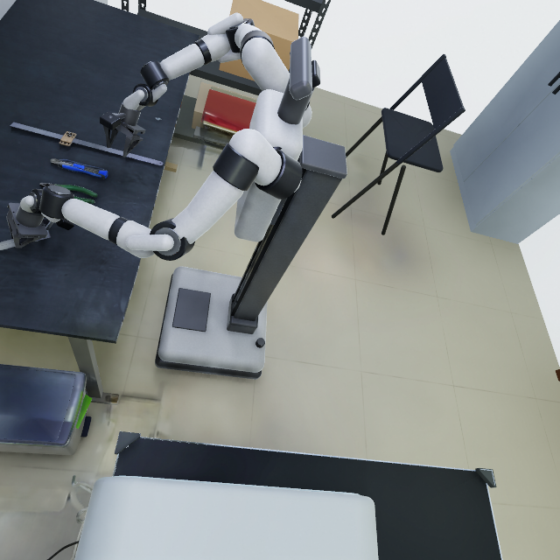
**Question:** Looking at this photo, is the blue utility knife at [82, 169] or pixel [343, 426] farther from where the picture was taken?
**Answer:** Pixel [343, 426]

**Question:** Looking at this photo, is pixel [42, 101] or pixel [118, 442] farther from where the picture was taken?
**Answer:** Pixel [42, 101]

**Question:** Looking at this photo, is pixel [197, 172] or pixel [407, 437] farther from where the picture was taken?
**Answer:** Pixel [197, 172]

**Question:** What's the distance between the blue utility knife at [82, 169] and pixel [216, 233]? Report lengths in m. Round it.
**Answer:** 1.1 m

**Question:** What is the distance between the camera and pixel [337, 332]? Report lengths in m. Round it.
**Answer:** 2.3 m

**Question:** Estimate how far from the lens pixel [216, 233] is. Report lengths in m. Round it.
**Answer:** 2.4 m

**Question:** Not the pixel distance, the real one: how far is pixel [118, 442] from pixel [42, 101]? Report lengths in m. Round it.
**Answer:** 1.2 m

